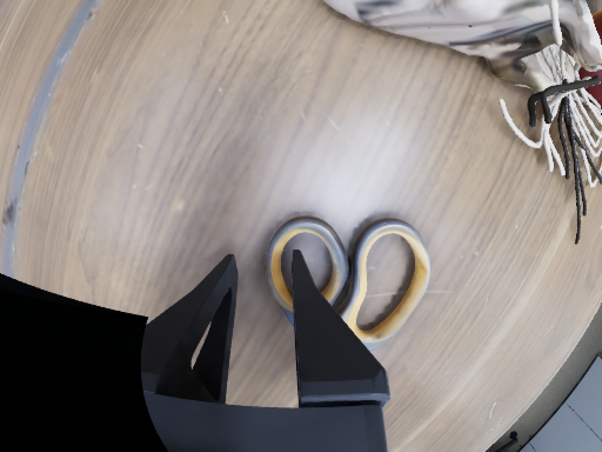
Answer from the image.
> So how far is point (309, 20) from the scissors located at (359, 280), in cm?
It comes to 13.6 centimetres.
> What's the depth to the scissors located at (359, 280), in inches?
Around 5.5 inches.
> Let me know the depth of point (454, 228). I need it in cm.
14.9 centimetres.
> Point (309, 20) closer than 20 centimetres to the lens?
Yes.
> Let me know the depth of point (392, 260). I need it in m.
About 0.153 metres.
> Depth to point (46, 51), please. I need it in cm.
Maybe 12.5 centimetres.
